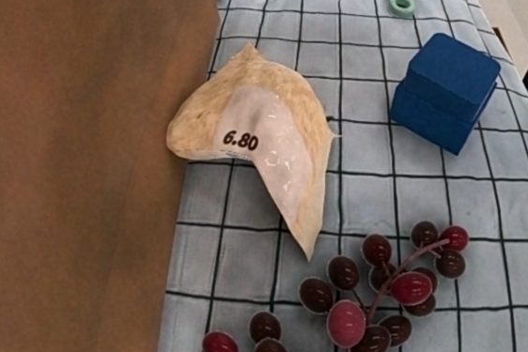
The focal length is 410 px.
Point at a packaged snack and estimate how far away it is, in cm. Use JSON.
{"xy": [218, 111], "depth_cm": 25.5}
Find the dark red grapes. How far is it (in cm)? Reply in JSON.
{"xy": [418, 300], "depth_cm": 20.1}
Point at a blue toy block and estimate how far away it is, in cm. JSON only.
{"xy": [456, 92], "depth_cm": 25.2}
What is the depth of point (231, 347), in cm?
19.8
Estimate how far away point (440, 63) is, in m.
0.268
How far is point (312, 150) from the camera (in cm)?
25.9
